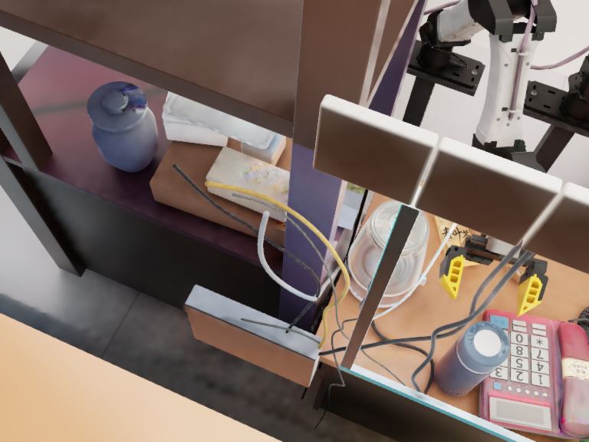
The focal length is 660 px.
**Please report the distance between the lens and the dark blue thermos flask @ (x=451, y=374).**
~99.2 centimetres.

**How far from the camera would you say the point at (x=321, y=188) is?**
~76.2 centimetres.

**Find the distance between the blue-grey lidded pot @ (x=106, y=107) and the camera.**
~97.4 centimetres.

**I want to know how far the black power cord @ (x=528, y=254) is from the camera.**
~56.5 centimetres.

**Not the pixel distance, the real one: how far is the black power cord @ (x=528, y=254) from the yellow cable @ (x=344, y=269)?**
~30.1 centimetres.

